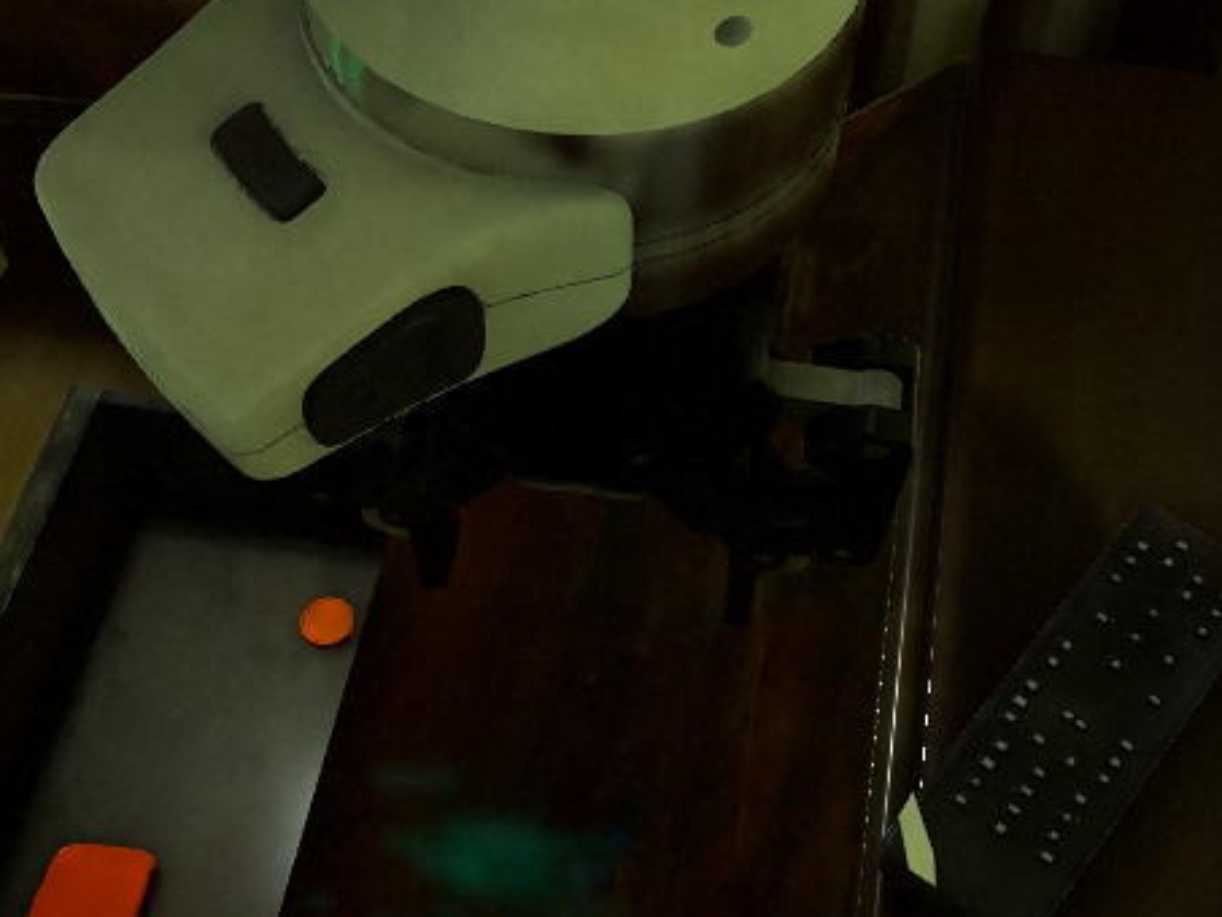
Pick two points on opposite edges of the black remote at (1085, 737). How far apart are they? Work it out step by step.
Physical size ≈ 5.1 cm
Edges: (1003, 680), (1146, 779)
Size in the image = √((1146 - 1003)² + (779 - 680)²) = 174 px
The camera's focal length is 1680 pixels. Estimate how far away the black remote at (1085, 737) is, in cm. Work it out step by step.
Depth = focal length · physical size / size in the image = 1680 · 5.1 / 174 = 49.2 cm
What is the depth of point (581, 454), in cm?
32.0
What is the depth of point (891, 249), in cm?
67.6
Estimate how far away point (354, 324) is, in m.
0.238
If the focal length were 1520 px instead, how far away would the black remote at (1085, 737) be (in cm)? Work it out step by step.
Depth = focal length · physical size / size in the image = 1520 · 5.1 / 174 = 44.6 cm
